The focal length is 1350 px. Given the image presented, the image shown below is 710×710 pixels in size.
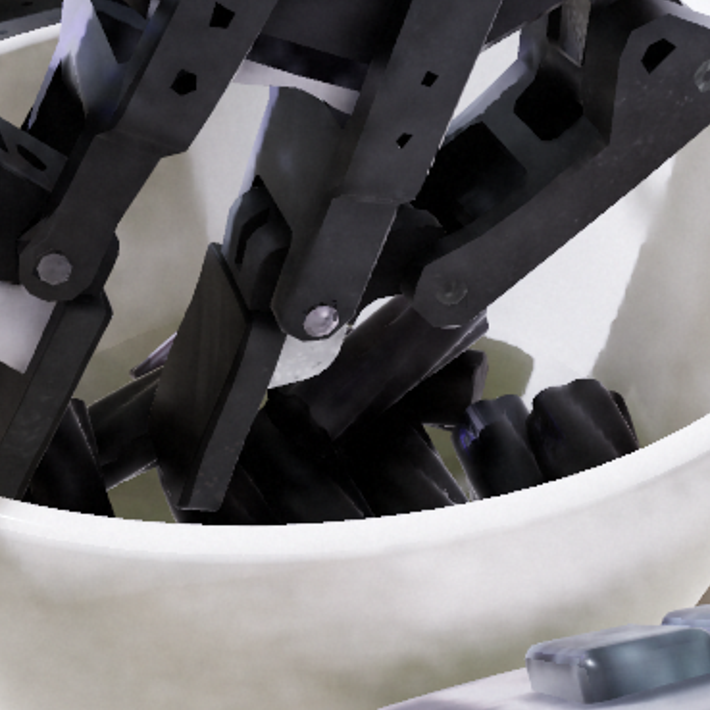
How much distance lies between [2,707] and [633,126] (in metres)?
0.115

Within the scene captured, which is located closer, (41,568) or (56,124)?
(41,568)

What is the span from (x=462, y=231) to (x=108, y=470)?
0.076m

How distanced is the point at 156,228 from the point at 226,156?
19 millimetres

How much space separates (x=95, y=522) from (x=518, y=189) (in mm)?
91

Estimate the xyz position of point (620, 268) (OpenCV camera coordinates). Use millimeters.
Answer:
(47, -15, 238)

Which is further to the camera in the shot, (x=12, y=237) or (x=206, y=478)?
(x=206, y=478)

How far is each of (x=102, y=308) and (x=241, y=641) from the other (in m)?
0.063

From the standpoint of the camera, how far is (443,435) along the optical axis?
25.4 centimetres

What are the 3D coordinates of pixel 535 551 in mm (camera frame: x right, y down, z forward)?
(18, 19, 133)

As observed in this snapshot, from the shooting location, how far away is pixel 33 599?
0.135m

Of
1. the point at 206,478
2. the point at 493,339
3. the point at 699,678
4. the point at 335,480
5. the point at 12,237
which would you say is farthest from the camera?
the point at 493,339

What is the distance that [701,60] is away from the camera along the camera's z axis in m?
0.186

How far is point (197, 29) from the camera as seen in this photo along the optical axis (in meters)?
0.153

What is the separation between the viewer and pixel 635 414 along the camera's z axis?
23.2 centimetres

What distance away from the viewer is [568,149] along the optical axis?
19.2 centimetres

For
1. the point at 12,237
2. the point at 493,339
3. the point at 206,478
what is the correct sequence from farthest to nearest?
the point at 493,339 → the point at 206,478 → the point at 12,237

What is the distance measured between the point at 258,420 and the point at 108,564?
0.114 metres

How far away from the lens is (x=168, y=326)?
262mm

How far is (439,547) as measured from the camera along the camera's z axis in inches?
5.06

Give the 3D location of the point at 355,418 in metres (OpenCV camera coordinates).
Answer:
(0.000, 0.011, 0.232)

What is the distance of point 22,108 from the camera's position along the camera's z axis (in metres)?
0.238

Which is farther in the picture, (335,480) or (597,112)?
(335,480)
